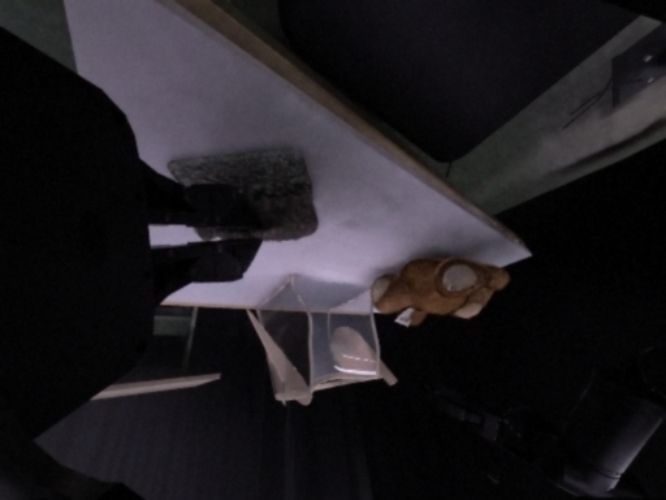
Along the approach axis only, how far from the fingertips to the clear tote bag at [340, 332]?
a. 11.7 cm b. 17.4 cm c. 25.8 cm
Answer:
c
do i go right to grab the clear tote bag?
a. Yes b. No
Answer:
a
Tell me whether the brown teddy bear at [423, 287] is left or right of the end effector.
a. left b. right
Answer:
b
